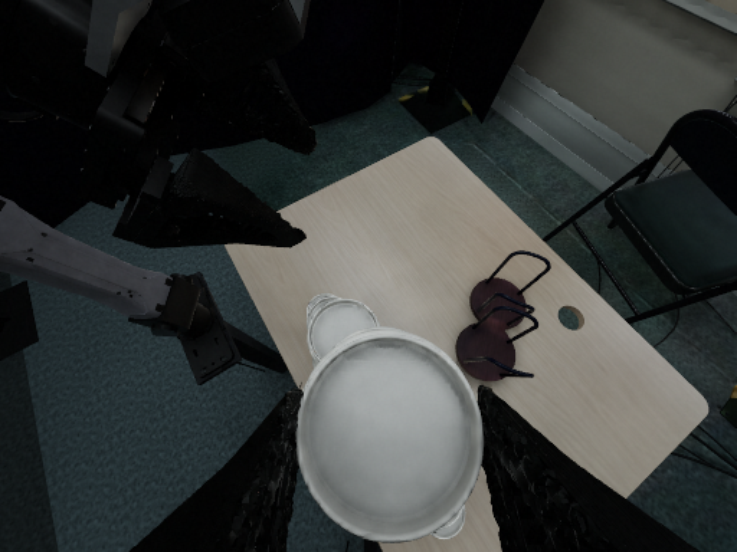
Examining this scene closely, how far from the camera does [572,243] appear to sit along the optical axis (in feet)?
4.561

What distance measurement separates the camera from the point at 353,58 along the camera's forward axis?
148.0 centimetres

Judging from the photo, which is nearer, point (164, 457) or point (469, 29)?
point (164, 457)

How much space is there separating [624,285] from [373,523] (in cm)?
165.7

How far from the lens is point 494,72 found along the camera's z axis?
1.403 meters

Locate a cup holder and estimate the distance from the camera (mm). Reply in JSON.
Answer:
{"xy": [498, 315], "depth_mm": 572}

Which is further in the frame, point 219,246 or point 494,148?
point 494,148

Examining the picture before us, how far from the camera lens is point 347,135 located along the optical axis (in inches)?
66.00

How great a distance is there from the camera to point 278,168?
157.7cm

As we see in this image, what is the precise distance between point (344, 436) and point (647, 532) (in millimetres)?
74

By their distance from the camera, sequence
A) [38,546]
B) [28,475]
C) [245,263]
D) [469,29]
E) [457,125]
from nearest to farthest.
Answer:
1. [245,263]
2. [38,546]
3. [28,475]
4. [469,29]
5. [457,125]

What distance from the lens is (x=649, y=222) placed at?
93.7cm

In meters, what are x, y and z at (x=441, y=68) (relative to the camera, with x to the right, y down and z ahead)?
(0.395, -1.129, 1.602)

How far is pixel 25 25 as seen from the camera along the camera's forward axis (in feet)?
0.328

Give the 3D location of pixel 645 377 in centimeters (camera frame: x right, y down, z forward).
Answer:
(50.7, 18.6, 54.0)

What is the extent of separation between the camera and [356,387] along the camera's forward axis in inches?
4.03

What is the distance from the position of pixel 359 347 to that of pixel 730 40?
5.456 feet

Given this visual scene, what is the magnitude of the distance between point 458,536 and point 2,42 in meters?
0.642
